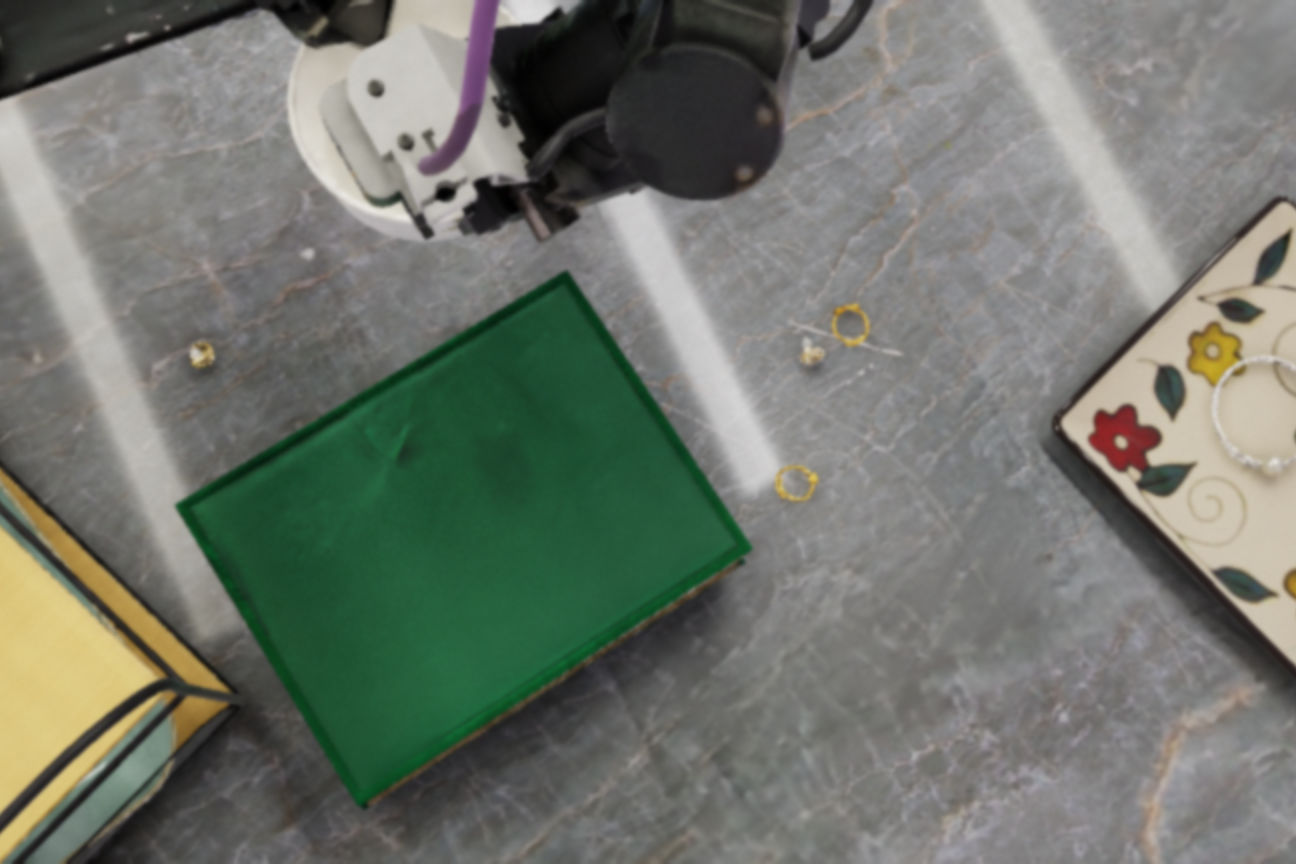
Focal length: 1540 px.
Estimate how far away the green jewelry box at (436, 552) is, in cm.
75.7
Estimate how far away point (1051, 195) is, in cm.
91.6
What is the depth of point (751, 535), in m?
0.86
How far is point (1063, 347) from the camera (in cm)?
89.7
